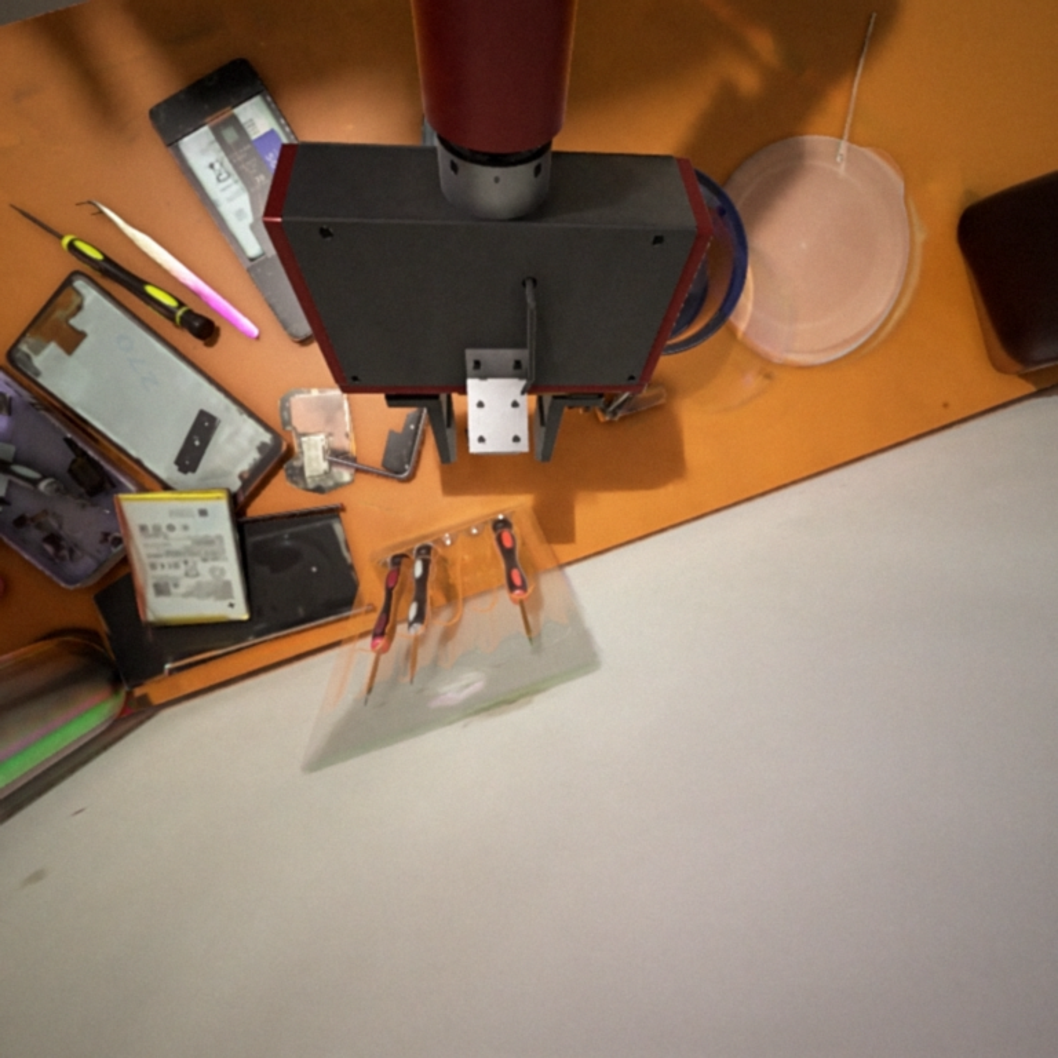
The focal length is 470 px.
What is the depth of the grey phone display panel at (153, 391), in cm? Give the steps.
Physical span ≈ 8.2 cm
Edge pixels: (109, 447), (184, 354)
Apparent span = √((184 - 109)² + (447 - 354)²) = 119 px
Distance from the camera = focal length · physical span / apparent span = 470 · 8.2 / 119 = 32.4 cm
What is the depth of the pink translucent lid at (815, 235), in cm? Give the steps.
Physical span ≈ 16.1 cm
Edge pixels: (814, 136), (818, 365)
Apparent span = √((818 - 814)² + (365 - 136)²) = 229 px
Distance from the camera = focal length · physical span / apparent span = 470 · 16.1 / 229 = 33.0 cm
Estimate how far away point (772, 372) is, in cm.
35.9
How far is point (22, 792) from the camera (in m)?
0.277
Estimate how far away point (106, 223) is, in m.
0.311
